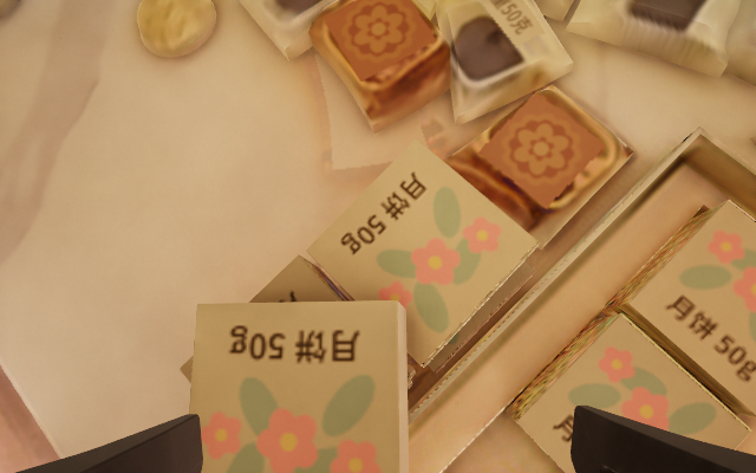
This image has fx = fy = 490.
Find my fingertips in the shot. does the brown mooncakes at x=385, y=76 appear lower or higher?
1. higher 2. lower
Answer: 1.
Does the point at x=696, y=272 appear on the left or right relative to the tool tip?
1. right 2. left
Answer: 1.
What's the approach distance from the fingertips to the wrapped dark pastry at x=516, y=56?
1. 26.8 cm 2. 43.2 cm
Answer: 1.
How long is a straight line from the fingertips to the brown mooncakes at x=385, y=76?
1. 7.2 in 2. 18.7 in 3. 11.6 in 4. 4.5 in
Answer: 3.
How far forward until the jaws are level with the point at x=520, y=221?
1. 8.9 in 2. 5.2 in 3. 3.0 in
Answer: 1.
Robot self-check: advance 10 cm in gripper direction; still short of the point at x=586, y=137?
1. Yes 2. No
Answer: 1.
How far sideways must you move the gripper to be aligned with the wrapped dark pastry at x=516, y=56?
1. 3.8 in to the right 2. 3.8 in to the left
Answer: 1.
